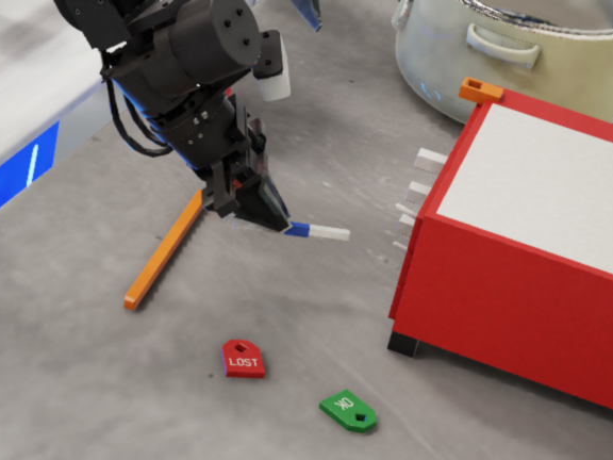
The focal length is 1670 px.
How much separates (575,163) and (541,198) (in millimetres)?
77

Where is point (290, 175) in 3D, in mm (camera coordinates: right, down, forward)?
(-15, -51, 1550)

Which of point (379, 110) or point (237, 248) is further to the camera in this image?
point (379, 110)

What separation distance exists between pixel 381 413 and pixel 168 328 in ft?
0.59

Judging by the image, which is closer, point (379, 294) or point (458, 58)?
point (379, 294)

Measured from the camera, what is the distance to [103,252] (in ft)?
4.55

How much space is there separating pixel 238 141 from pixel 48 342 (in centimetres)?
21.2

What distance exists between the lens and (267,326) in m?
1.35

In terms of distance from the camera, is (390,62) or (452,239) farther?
(390,62)

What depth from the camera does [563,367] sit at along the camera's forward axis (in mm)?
1310

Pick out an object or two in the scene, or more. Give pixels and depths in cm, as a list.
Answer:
- green tag (345, 406): 127.3 cm
- red tag (244, 361): 129.4 cm
- chest (610, 257): 128.6 cm
- bar (148, 270): 136.1 cm

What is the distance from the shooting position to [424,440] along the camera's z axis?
49.93 inches

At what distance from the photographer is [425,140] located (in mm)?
1657

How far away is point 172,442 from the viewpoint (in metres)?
1.21

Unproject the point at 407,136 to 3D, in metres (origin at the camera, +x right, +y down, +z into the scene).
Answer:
(0.099, -0.092, 1.655)

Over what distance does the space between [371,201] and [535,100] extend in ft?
0.58

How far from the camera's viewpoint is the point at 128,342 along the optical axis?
1.29 metres

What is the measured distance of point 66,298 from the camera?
4.349ft
